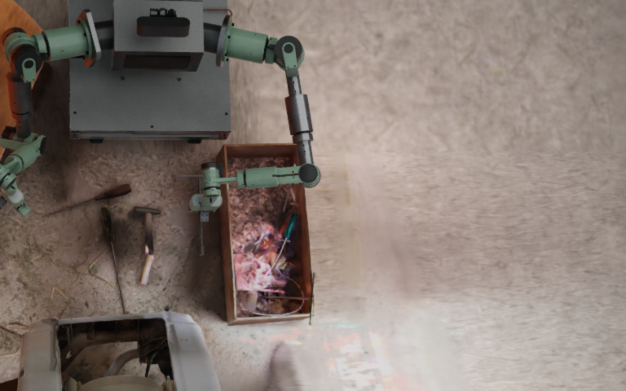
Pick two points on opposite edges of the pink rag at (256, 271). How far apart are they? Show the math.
Physical size ≈ 11.2 cm
Endpoints: (255, 291), (257, 259)
Size in the image = √((257 − 255)² + (291 − 259)²) = 32 px
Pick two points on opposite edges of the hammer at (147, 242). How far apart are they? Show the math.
Physical size ≈ 26.8 cm
Endpoints: (147, 206), (147, 282)
Size in the image = 282 − 206 = 76 px
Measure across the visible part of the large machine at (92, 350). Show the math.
Physical size ≈ 57.6 cm
Endpoints: (20, 350), (208, 350)
Size in the image = 208 − 20 = 188 px
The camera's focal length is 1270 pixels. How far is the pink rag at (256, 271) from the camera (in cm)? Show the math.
Depth = focal length × physical size ÷ size in the image = 1270 × 11.2 ÷ 32 = 444.5 cm
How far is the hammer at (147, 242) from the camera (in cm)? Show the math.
Depth = focal length × physical size ÷ size in the image = 1270 × 26.8 ÷ 76 = 447.8 cm
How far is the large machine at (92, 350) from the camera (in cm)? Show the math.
Depth = focal length × physical size ÷ size in the image = 1270 × 57.6 ÷ 188 = 389.1 cm
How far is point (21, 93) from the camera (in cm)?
394.6
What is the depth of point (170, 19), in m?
3.714
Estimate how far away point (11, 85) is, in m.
3.930
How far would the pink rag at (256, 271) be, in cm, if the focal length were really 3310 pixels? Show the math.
Depth = focal length × physical size ÷ size in the image = 3310 × 11.2 ÷ 32 = 1158.5 cm
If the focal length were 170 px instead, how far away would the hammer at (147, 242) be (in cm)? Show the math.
Depth = focal length × physical size ÷ size in the image = 170 × 26.8 ÷ 76 = 59.9 cm
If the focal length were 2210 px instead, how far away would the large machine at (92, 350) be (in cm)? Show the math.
Depth = focal length × physical size ÷ size in the image = 2210 × 57.6 ÷ 188 = 677.1 cm
